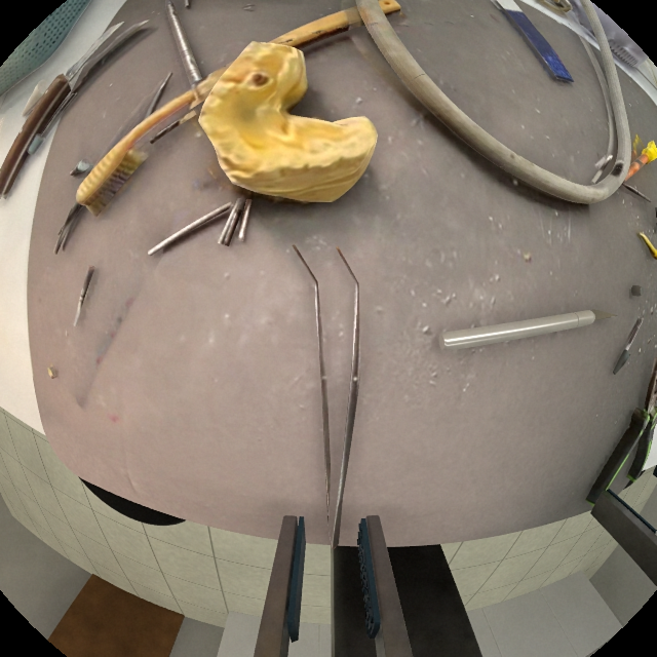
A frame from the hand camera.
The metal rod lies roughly 218 millimeters from the fingertips.
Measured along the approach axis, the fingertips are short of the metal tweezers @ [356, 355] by 13 millimeters.
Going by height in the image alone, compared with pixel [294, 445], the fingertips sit lower.
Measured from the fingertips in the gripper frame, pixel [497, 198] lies 71 millimeters to the right, 146 millimeters up and 17 millimeters forward.
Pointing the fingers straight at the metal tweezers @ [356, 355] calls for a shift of 9 millimeters to the right and 80 millimeters up.
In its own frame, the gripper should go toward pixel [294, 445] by 16 millimeters to the left and 38 millimeters up.
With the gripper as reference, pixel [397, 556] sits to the right.
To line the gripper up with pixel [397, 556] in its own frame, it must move 203 millimeters down.
